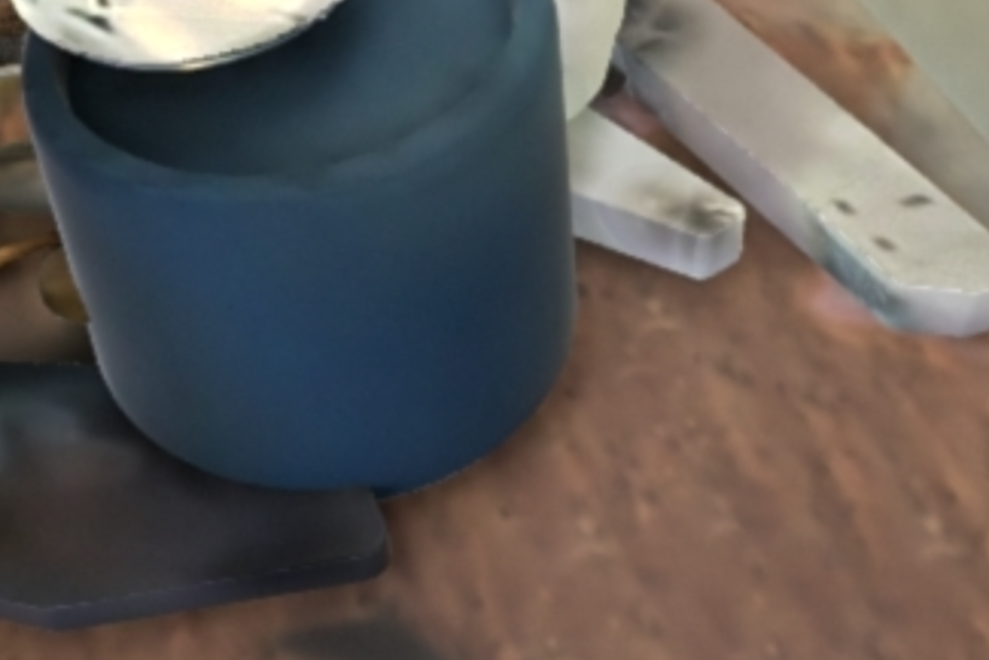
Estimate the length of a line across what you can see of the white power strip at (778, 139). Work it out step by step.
Physical span ~ 5.1 cm
Endpoints: (735, 188), (822, 91)
Apparent span = sqrt((822 - 735)**2 + (188 - 91)**2) = 130 px
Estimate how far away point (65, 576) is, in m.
0.485
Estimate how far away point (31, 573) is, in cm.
48.8
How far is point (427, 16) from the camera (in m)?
0.469
